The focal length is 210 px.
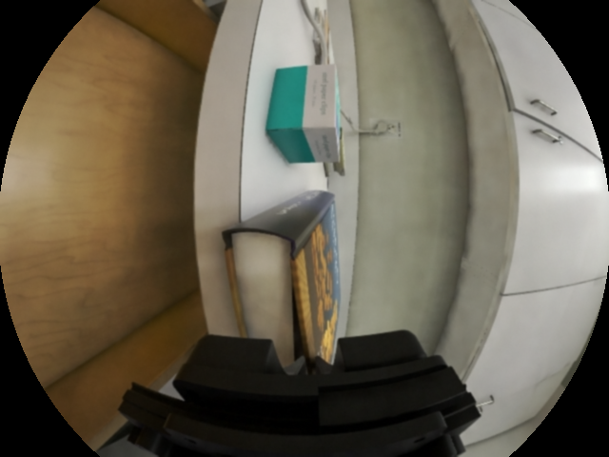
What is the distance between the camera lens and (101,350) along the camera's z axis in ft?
0.39

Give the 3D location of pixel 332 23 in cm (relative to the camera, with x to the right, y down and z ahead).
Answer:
(11.6, -84.5, 57.2)

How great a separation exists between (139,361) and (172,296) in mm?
122

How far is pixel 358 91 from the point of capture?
633mm

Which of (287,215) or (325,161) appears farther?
(325,161)

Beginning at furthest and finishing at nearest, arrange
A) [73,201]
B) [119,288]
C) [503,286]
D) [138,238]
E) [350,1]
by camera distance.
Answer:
1. [350,1]
2. [503,286]
3. [138,238]
4. [119,288]
5. [73,201]

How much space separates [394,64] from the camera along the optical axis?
58.3cm

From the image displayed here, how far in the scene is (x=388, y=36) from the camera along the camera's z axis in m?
0.56

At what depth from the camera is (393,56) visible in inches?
22.69

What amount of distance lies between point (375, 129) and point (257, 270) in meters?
0.67

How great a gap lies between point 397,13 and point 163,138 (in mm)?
1074

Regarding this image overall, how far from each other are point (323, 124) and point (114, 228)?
0.734 feet

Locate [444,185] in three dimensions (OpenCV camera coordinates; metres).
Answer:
(0.495, -0.153, 0.621)

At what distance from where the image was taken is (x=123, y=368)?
11.1 centimetres

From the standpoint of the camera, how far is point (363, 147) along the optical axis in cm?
66.3

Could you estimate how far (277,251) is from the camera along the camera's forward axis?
0.354 feet

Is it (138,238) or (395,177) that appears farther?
(395,177)

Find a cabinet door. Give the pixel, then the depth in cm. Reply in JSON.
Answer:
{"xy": [534, 229], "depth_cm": 29.2}
